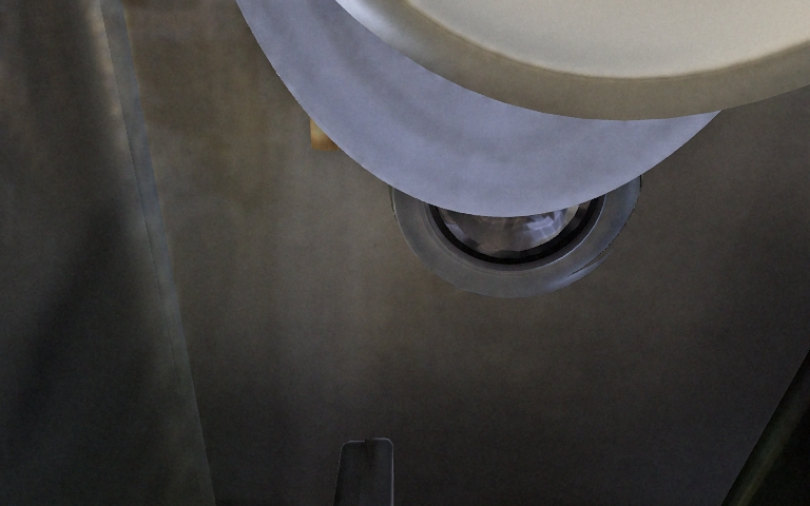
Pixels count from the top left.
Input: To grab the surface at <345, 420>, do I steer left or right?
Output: Left
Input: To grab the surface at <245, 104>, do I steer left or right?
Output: Left
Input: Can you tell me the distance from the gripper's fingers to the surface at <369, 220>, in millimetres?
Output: 125 millimetres
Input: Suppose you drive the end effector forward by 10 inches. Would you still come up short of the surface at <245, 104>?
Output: No
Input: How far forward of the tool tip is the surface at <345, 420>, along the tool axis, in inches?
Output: 4.9 inches
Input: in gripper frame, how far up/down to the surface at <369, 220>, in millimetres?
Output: 13 millimetres up
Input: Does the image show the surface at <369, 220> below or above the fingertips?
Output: Above
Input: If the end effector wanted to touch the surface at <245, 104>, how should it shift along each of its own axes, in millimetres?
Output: 59 millimetres to the left, 66 millimetres up, 127 millimetres forward
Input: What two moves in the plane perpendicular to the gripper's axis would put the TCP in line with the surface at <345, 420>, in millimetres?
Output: 26 millimetres to the left, 117 millimetres down
